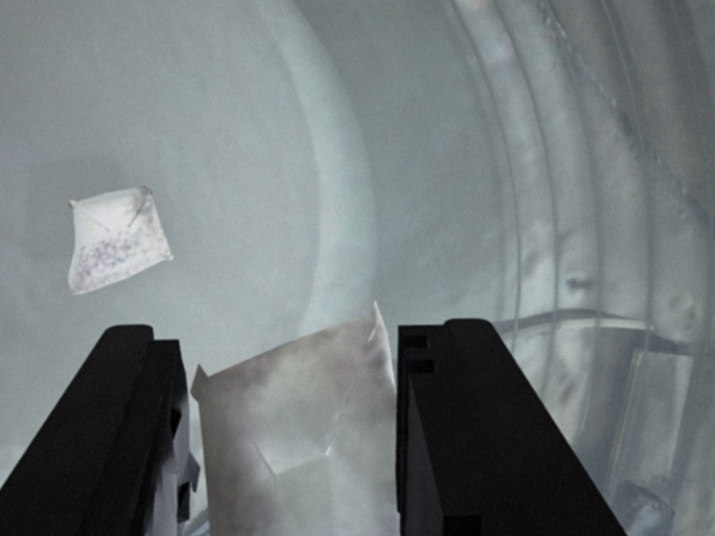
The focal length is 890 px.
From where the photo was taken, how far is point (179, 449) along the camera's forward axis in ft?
0.218

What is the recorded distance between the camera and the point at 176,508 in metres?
0.065

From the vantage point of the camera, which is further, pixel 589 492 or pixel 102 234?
pixel 102 234

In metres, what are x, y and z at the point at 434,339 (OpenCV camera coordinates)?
(0.006, 0.005, 0.066)

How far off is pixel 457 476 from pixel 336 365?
2.7cm

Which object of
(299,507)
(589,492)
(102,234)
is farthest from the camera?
(102,234)

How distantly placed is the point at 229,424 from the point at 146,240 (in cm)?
12.1

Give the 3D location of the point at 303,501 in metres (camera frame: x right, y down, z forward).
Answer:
(-0.004, 0.019, 0.072)

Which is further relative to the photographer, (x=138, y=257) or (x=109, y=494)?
(x=138, y=257)

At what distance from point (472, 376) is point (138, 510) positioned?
24 millimetres

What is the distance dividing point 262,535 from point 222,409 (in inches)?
0.42

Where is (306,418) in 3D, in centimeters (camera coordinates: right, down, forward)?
(-0.4, 1.2, 7.4)

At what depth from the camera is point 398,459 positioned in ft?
0.232

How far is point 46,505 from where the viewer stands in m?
0.047

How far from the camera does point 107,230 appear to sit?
183 millimetres

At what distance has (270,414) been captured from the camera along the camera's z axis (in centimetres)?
7.4

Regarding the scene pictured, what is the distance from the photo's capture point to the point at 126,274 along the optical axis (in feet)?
0.616

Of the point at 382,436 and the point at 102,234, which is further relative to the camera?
the point at 102,234

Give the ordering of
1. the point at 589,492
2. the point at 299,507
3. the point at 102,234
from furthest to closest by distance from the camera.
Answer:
the point at 102,234 > the point at 299,507 > the point at 589,492

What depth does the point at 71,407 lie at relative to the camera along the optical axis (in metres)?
0.057

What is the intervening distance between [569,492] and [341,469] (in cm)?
2.8

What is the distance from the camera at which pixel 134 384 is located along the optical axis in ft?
0.199
